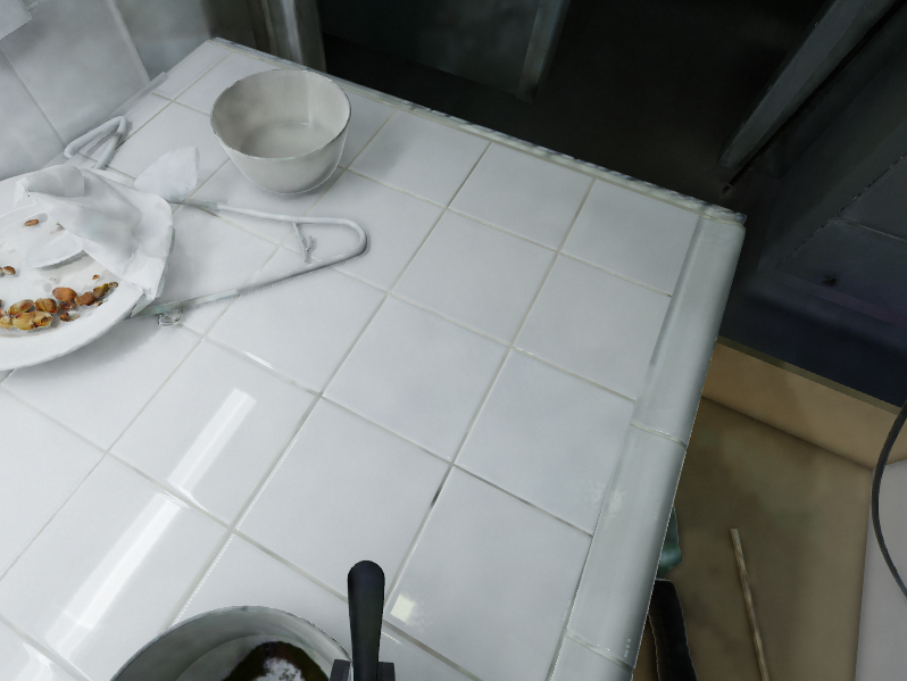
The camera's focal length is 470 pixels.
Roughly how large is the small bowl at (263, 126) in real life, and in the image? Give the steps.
Physical span ≈ 12.3 cm
Edge pixels: (210, 112), (344, 143)
Apparent span = √((344 - 210)² + (143 - 112)²) = 138 px
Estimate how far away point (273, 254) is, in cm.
41.7
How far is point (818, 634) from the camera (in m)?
0.440
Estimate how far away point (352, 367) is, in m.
0.366
